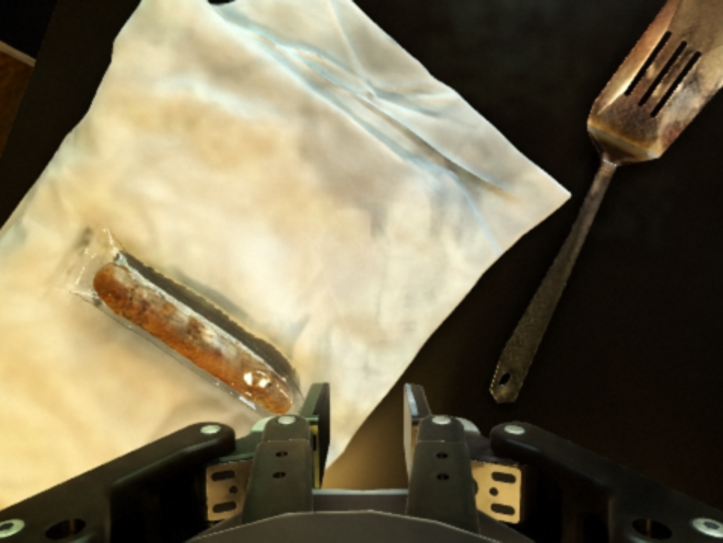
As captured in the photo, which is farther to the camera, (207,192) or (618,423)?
(618,423)

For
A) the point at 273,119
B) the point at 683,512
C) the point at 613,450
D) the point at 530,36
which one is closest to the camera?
the point at 683,512

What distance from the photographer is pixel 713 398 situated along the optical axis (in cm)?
33.5

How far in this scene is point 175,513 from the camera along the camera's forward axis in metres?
0.125

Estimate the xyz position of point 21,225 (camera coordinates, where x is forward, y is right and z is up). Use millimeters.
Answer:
(310, -205, 28)

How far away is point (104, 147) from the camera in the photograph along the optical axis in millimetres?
300

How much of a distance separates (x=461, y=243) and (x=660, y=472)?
208mm

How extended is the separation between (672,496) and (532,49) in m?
0.292

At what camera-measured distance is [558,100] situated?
1.049ft

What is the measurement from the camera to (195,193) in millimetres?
305

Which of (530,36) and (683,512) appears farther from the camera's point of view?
(530,36)

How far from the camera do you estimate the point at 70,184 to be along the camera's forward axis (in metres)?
0.304

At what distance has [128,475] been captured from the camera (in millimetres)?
105

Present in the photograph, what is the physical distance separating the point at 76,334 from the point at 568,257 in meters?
0.309

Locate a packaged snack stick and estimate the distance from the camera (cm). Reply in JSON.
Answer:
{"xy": [139, 309], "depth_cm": 29.3}

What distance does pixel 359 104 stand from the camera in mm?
306

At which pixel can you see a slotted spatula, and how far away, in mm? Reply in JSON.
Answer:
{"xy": [714, 23], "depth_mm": 279}

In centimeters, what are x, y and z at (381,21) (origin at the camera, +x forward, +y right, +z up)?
(31.5, 1.3, 15.5)

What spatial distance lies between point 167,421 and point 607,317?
0.957 ft
